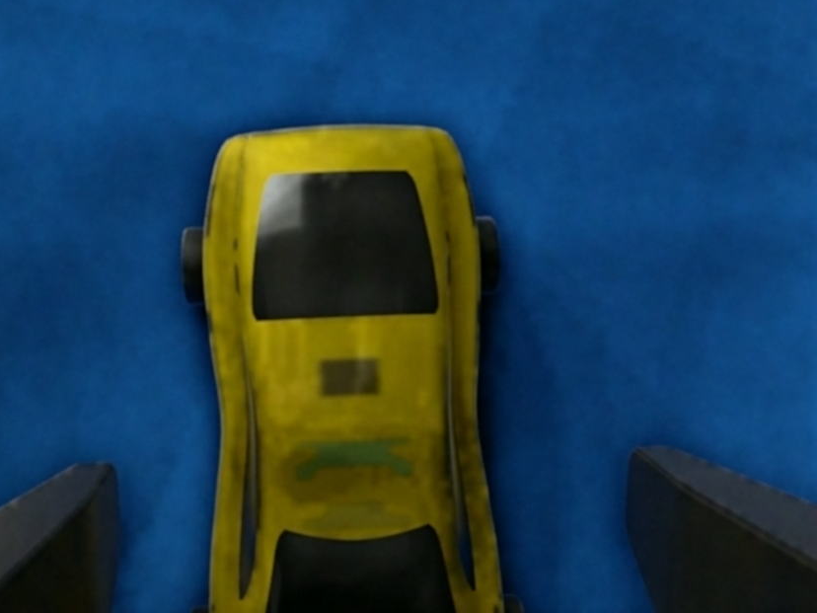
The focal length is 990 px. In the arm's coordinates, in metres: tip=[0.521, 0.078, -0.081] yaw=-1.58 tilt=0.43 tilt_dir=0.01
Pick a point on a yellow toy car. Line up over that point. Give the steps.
Yellow toy car: at (393, 251)
Going straight down, the gripper lands at: (371, 499)
Gap right in the image ≈ 0.003 m
Gap up in the image ≈ 0.027 m
Image right, in the arm's axes = (cos(yaw), sin(yaw)) = (cos(-1.58), sin(-1.58)) = (-0.009, -1.000)
Image up, in the arm's axes = (-sin(yaw), cos(yaw)) = (1.000, -0.009)
Move = gap right × image right + gap up × image up = 0.003 × (-0.009, -1.000) + 0.027 × (1.000, -0.009) = (0.027, -0.003) m
Target = tip + move = (0.521, 0.078) + (0.027, -0.003) = (0.548, 0.075) m
Length of the move = √(0.027² + (-0.003)²) = 0.027 m
Already lined up (within 0.02 m)? 0.027 ≥ 0.02, so no
